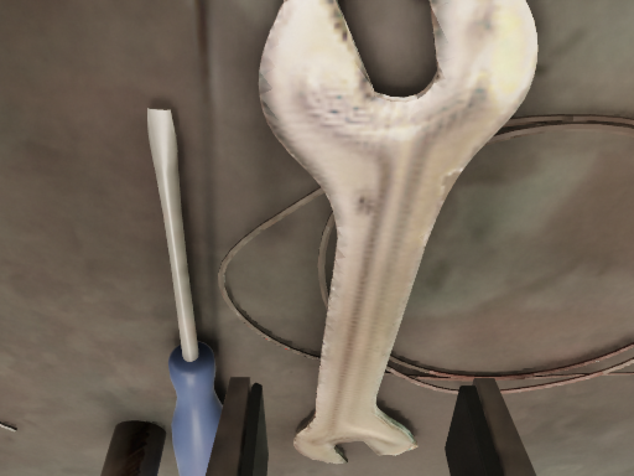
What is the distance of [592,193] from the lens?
11.9 centimetres

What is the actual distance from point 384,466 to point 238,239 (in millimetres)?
155

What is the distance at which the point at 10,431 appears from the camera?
0.21m

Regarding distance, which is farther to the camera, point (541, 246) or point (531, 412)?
point (531, 412)

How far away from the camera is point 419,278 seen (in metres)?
0.14

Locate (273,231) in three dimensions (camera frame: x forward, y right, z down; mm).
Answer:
(128, -11, -2)

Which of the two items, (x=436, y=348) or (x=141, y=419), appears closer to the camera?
(x=436, y=348)

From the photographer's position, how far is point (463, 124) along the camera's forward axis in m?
0.10

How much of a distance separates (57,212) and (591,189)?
125mm

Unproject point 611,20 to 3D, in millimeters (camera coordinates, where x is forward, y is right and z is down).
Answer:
(91, 51, -38)

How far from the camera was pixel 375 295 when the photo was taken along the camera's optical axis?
0.14 meters

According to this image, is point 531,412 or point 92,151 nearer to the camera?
point 92,151

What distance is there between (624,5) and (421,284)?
0.258ft

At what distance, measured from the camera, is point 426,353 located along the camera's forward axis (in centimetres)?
16.7

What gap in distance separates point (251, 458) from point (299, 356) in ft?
0.26

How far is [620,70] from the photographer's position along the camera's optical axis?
0.10 m

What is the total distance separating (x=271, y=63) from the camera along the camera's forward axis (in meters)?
0.09
